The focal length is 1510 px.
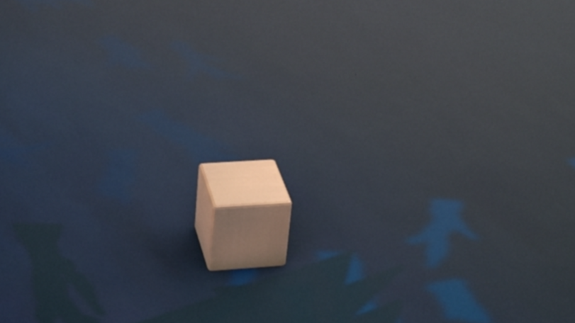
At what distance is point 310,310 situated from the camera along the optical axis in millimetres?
363

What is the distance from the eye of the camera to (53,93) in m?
0.437

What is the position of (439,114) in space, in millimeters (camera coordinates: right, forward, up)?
(45, 446, 14)

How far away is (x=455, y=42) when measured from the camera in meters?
0.485

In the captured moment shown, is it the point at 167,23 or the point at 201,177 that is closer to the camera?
the point at 201,177

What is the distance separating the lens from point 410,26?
49.2 cm

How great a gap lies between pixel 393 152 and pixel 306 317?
8.1 centimetres

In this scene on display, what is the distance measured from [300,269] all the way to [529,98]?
0.118 m

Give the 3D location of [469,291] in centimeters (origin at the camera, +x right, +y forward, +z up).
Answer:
(4.5, 37.4, -3.2)

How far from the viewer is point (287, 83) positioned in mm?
454

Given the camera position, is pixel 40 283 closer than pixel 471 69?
Yes

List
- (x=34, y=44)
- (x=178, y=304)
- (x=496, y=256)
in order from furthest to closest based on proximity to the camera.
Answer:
(x=34, y=44) → (x=496, y=256) → (x=178, y=304)

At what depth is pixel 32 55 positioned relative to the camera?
0.454 metres

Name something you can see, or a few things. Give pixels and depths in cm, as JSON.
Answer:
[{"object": "tiny wooden block", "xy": [249, 220], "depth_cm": 36.7}]

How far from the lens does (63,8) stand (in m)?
0.481

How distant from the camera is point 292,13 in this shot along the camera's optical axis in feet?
1.615

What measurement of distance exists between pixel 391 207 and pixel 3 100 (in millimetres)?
116

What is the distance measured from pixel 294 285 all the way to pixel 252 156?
0.059 m
